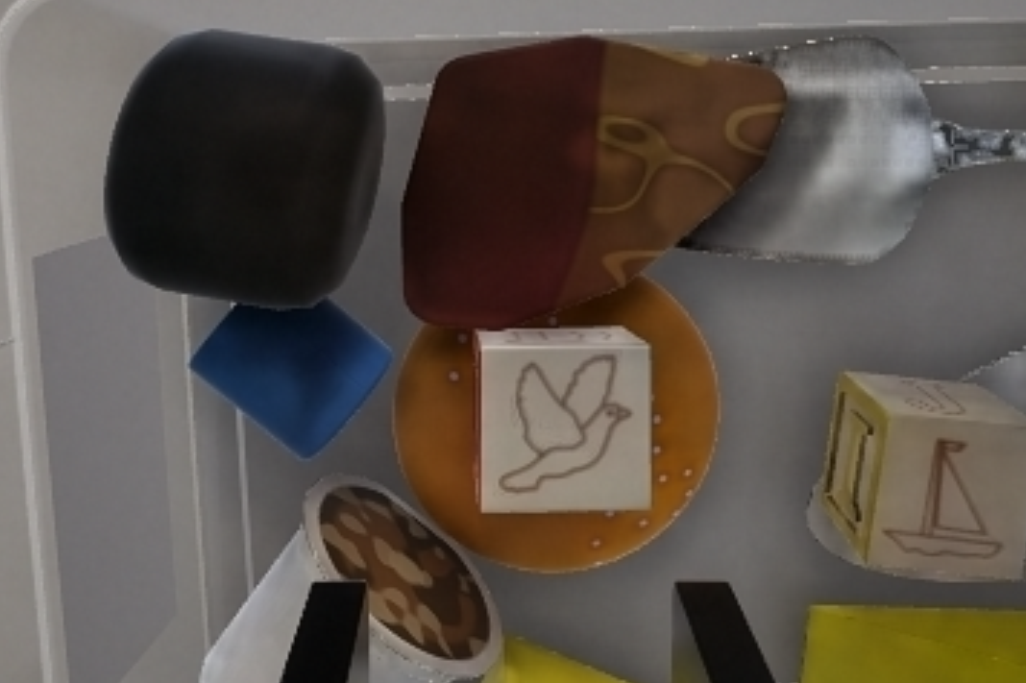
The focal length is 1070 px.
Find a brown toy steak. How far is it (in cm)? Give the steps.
Location: (523, 171)
Edges: (412, 163), (708, 213)
Size in the image = √((708 − 412)² + (213 − 163)²) = 300 px
Real size ≈ 6.0 cm
Depth = focal length × real size / size in the image = 1070 × 6.0 / 300 = 21.4 cm
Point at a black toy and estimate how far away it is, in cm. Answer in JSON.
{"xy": [260, 203], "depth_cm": 17.9}
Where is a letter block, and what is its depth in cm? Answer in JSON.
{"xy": [906, 508], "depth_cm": 20.3}
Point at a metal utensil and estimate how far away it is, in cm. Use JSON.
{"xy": [842, 197], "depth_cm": 22.5}
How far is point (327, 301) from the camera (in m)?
0.216
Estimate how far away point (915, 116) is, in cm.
22.3
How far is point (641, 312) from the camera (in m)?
0.221
